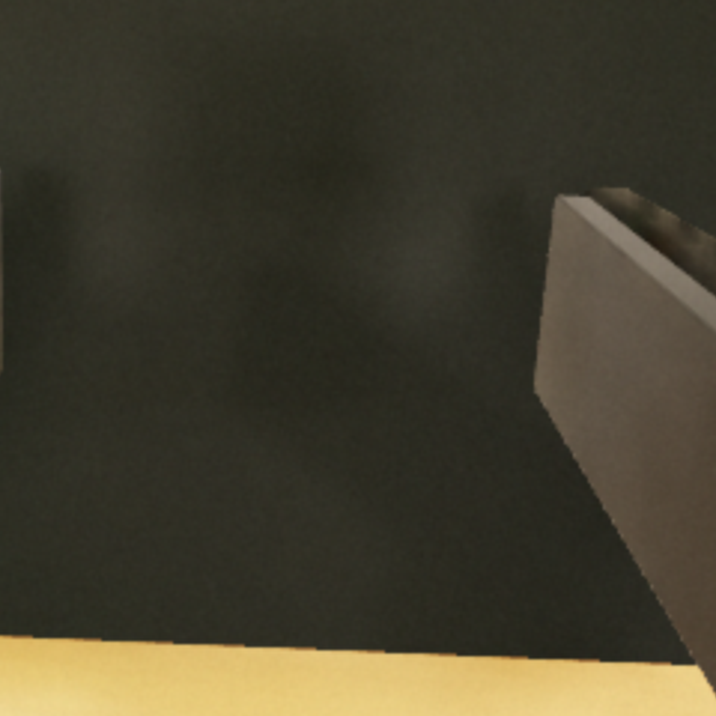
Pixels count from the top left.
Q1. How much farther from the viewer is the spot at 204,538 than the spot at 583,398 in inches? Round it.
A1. About 2 in.

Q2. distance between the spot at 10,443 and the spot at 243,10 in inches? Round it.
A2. About 3 in.

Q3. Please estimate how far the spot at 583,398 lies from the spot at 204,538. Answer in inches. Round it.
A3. About 3 in.

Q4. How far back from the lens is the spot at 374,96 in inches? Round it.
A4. About 6 in.

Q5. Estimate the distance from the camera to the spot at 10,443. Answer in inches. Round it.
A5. About 6 in.

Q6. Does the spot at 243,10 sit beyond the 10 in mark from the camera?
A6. No.

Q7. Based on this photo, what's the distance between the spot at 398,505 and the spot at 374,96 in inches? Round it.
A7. About 2 in.

